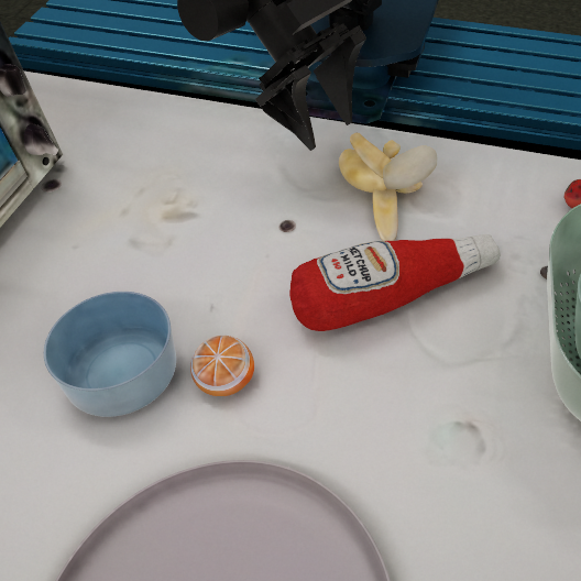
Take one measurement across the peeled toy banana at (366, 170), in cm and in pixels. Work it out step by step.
True size ≈ 9.3 cm
Edges: (340, 156), (406, 193)
Size in pixels = √((406 - 340)² + (193 - 156)²) = 76 px
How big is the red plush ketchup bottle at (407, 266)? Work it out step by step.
True size ≈ 22.9 cm
Edges: (291, 304), (493, 239)
Size in pixels = √((493 - 291)² + (304 - 239)²) = 212 px
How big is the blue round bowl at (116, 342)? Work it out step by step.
True size ≈ 12.1 cm
Edges: (79, 303), (151, 402)
Size in pixels = √((151 - 79)² + (402 - 303)²) = 122 px
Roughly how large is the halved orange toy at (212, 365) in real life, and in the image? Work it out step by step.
True size ≈ 5.9 cm
Edges: (190, 365), (254, 365)
Size in pixels = 254 - 190 = 64 px
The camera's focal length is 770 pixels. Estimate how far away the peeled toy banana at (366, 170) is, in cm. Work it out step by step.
Distance from the camera = focal length · true size / size in pixels = 770 · 9.3 / 76 = 94.2 cm
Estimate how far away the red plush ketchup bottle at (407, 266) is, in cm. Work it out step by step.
Distance from the camera = focal length · true size / size in pixels = 770 · 22.9 / 212 = 83.2 cm
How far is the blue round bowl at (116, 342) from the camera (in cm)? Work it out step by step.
Distance from the camera = focal length · true size / size in pixels = 770 · 12.1 / 122 = 76.4 cm
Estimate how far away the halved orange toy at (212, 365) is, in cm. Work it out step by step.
Distance from the camera = focal length · true size / size in pixels = 770 · 5.9 / 64 = 71.0 cm
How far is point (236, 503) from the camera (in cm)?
65.3
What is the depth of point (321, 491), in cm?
65.3
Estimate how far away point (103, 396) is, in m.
0.679
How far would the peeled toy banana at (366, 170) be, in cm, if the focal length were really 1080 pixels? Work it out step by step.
Distance from the camera = focal length · true size / size in pixels = 1080 · 9.3 / 76 = 132.2 cm
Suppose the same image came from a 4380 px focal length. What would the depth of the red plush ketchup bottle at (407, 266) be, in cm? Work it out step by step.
Distance from the camera = focal length · true size / size in pixels = 4380 · 22.9 / 212 = 473.1 cm
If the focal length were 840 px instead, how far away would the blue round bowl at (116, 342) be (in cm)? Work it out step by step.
Distance from the camera = focal length · true size / size in pixels = 840 · 12.1 / 122 = 83.3 cm
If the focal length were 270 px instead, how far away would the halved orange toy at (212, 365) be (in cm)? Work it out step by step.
Distance from the camera = focal length · true size / size in pixels = 270 · 5.9 / 64 = 24.9 cm
